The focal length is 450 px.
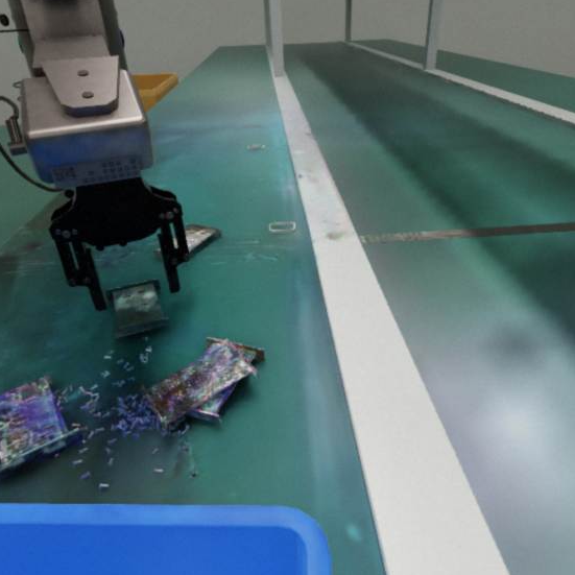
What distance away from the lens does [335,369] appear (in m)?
0.308

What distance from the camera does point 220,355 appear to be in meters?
0.301

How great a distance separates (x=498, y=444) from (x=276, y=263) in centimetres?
25.4

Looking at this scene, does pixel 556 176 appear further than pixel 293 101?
No

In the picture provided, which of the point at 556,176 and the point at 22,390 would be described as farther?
the point at 556,176

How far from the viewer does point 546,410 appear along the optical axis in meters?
0.277

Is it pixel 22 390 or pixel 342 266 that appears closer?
pixel 22 390

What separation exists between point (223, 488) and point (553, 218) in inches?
18.72

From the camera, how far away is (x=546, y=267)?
0.422m

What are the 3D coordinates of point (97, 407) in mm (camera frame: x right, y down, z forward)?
(-121, 76, 291)

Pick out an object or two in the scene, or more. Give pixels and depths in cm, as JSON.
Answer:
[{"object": "rectangular metal plate", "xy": [134, 319], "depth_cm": 35.7}]

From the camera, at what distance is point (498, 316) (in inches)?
14.19

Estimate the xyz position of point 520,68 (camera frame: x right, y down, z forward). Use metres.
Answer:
(0.858, -0.808, 1.638)

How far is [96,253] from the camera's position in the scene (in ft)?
1.575

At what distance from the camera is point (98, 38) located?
0.233m

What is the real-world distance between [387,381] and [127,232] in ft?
0.688

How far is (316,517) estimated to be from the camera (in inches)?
8.76

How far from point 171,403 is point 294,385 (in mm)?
79
